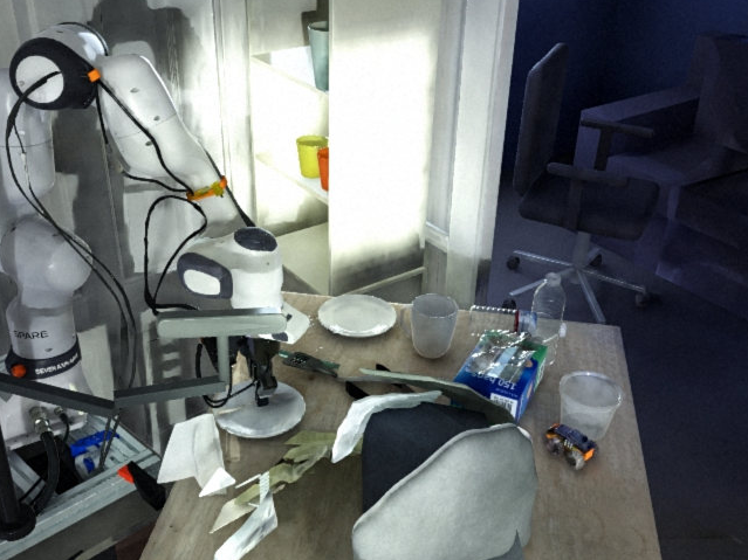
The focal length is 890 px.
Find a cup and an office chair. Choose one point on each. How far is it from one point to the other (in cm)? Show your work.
Cup: pixel (322, 80), depth ~ 190.0 cm
Office chair: pixel (577, 177), depth ~ 326.2 cm
Offset in the image plane ~ 87.1 cm
Depth offset = 326.2 - 190.0 = 136.2 cm
Distance = sqrt(offset in the image plane**2 + depth offset**2) = sqrt(87.1**2 + 136.2**2) = 161.7 cm
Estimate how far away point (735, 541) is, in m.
2.688
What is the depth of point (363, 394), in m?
1.692
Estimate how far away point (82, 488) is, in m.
1.537
